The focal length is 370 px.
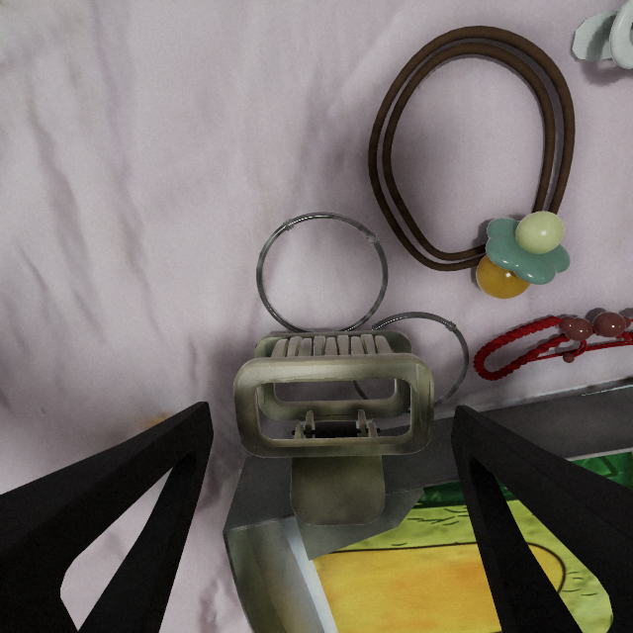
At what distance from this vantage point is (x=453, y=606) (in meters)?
0.19

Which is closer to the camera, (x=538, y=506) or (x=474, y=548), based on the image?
(x=538, y=506)

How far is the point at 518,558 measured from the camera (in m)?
0.08

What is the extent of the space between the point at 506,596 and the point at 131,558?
0.09 metres

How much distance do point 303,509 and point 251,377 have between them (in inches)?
1.60

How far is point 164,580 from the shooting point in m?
0.09

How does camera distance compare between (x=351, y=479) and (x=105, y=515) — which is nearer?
(x=105, y=515)

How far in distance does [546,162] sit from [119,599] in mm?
160

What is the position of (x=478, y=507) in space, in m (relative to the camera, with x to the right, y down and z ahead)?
(0.041, 0.049, 0.094)

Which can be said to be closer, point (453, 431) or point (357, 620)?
point (453, 431)

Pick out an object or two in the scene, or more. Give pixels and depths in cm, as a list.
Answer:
- red cord bracelet (572,328): 12.8 cm
- silver bangle (371,238): 11.9 cm
- flower hair tie (537,264): 10.1 cm

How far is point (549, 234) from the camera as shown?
97mm

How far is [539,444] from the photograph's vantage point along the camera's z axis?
12.2 centimetres

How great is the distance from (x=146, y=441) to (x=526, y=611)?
3.52 inches

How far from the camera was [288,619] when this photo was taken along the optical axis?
174 mm

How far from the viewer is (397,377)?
0.10 meters

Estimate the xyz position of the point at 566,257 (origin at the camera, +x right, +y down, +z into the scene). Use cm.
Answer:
(7.1, -1.7, 10.5)

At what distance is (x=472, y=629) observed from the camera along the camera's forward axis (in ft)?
0.65
